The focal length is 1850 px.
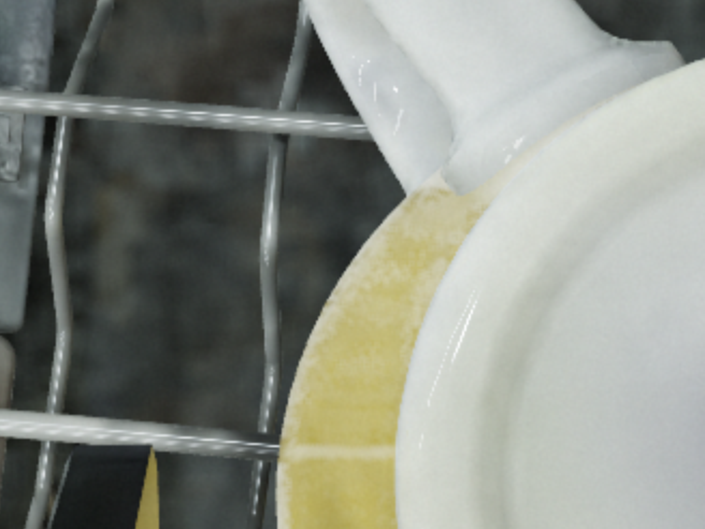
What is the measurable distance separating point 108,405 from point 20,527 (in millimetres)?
36

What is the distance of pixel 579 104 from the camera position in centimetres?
14.8

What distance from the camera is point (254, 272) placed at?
1.504 ft

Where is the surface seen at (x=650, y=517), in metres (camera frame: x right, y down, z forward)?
(0.021, 0.018, 0.133)

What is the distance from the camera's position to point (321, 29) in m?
0.225

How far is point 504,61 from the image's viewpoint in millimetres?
155

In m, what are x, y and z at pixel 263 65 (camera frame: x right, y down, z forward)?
(-0.022, -0.049, 0.463)

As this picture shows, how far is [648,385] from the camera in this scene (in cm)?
13.4

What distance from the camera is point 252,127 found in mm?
259

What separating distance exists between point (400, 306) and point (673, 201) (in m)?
0.024

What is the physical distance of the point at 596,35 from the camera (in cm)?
15.6

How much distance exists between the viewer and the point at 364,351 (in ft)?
0.508

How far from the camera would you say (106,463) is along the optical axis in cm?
14.6

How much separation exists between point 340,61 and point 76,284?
0.695ft

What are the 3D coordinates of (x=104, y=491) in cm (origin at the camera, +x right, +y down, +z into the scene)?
(-1.9, 1.7, 14.1)
